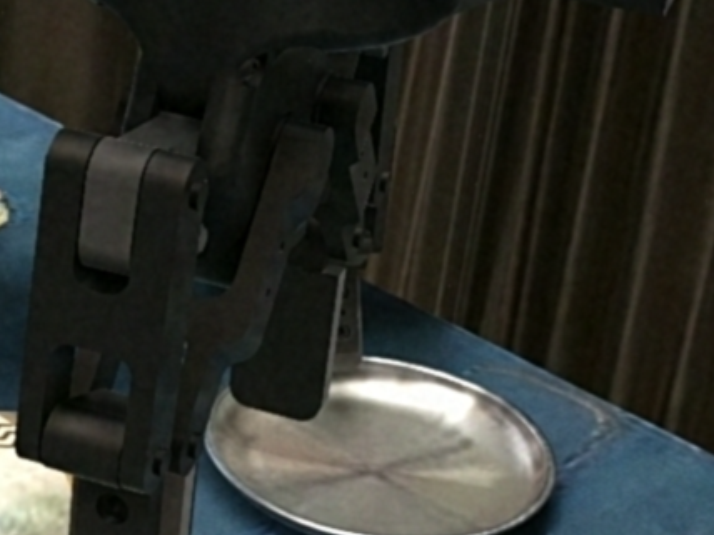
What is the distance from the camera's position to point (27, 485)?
65.2 cm

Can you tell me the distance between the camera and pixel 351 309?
2.665 ft

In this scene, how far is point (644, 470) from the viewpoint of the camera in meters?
0.822

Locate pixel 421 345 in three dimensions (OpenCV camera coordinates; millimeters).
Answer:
(28, 35, 891)

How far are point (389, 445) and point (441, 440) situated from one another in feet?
0.074

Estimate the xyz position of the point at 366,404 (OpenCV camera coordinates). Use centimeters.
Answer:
(0.4, 5.7, 83.5)

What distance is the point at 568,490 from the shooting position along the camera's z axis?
800 mm

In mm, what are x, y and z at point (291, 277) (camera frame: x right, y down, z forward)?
(-15, 2, 444)

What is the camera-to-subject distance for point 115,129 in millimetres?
369

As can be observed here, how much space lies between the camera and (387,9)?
0.343 m

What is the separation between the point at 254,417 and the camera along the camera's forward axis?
81.1cm

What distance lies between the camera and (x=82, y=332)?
12.92 inches

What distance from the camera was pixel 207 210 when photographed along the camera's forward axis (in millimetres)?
351
